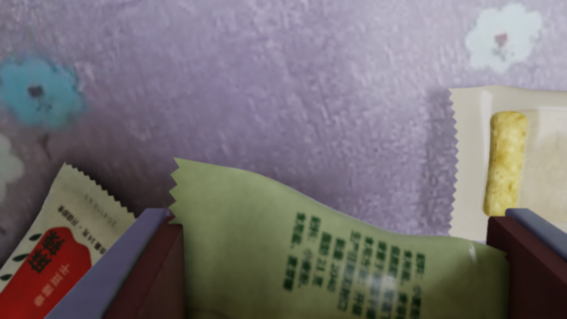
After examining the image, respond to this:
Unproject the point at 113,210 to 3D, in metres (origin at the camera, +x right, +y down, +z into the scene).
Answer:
(-0.046, 0.014, 0.154)

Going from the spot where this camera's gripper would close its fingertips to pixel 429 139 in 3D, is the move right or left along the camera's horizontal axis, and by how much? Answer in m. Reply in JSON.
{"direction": "right", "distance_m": 0.033}

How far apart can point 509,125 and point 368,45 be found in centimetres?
4.3

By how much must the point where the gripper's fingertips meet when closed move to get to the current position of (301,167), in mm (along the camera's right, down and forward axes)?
(-3, -17, 78)

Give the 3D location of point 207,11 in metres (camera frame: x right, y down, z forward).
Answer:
(-0.021, -0.040, 0.156)

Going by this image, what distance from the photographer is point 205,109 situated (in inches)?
6.42

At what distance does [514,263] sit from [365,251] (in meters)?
0.020

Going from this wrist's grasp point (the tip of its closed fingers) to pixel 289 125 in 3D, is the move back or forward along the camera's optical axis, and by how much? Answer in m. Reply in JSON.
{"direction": "forward", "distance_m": 0.074}

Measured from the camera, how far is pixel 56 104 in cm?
16.4

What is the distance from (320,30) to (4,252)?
116 millimetres

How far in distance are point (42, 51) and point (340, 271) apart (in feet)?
0.398

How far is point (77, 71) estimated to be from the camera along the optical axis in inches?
6.34

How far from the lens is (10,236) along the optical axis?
17.3cm

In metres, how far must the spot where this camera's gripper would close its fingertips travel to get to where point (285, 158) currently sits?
0.080

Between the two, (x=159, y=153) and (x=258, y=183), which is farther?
(x=159, y=153)

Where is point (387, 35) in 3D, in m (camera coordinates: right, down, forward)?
(0.028, -0.033, 0.155)

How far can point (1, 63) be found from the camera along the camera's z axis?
0.526 feet

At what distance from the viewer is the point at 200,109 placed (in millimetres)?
163

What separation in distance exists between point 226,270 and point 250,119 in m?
0.086

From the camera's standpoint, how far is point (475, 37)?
0.158m

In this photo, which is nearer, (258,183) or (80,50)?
(258,183)

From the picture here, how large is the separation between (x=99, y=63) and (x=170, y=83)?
21mm

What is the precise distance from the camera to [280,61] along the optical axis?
0.158 m

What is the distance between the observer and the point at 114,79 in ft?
0.529
